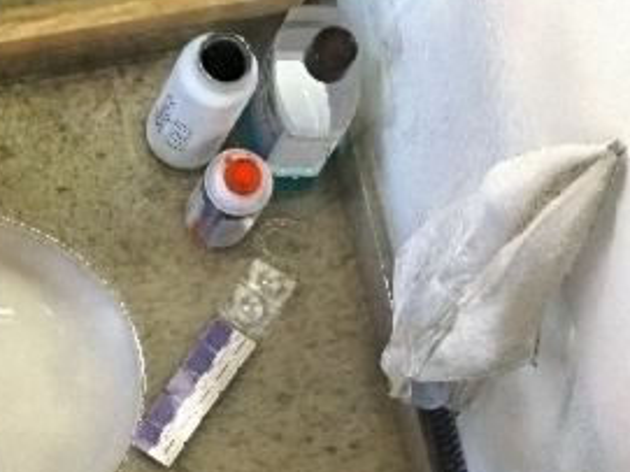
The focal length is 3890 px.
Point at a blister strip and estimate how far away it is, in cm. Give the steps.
Location: (173, 422)
Edges: (148, 453), (236, 330)
Span in pixels = √((236 - 148)² + (453 - 330)²) = 151 px
Real span ≈ 14.5 cm
Depth = focal length · real span / span in pixels = 3890 · 14.5 / 151 = 373.5 cm
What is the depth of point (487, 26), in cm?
325.0
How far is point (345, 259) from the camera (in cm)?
371.8
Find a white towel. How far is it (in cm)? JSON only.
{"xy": [470, 282], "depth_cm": 320.3}
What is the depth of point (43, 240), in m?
3.67
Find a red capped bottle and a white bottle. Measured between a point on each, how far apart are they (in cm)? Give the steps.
Red capped bottle: pixel (215, 215), depth ≈ 359.9 cm
White bottle: pixel (203, 63), depth ≈ 360.1 cm
Offset in the image plane ≈ 14.0 cm
Depth offset = 360.1 - 359.9 = 0.2 cm
Total distance = √(offset in the image plane² + depth offset²) = √(14.0² + 0.2²) = 14.0 cm
